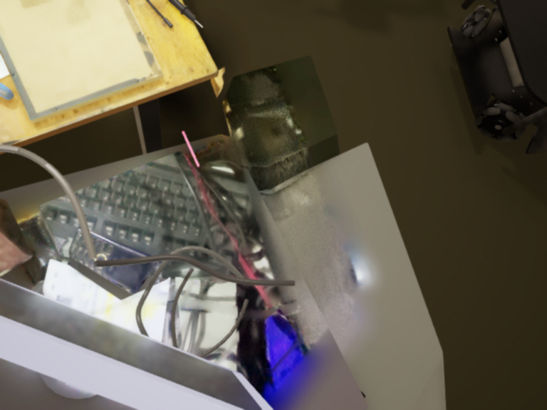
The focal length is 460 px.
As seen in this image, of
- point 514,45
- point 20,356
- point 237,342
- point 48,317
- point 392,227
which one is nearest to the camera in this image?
point 20,356

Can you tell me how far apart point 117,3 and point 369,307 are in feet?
2.04

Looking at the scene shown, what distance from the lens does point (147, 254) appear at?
68.1cm

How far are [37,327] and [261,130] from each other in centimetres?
50.7

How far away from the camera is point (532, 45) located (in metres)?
1.09

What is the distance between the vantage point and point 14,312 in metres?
0.38

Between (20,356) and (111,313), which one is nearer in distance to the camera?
(20,356)

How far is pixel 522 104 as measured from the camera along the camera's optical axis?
1.28m

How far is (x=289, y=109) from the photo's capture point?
0.80m

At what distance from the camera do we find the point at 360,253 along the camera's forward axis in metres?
0.82

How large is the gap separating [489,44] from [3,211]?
127.2 centimetres

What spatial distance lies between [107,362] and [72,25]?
48.6 centimetres

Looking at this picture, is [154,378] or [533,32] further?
[533,32]

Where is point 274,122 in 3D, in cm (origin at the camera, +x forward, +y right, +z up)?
(78.8, 0.2, 14.1)

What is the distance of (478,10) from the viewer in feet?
4.39

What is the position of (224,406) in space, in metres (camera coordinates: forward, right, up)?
(0.344, -0.036, -0.150)

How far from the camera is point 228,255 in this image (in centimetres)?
71.8
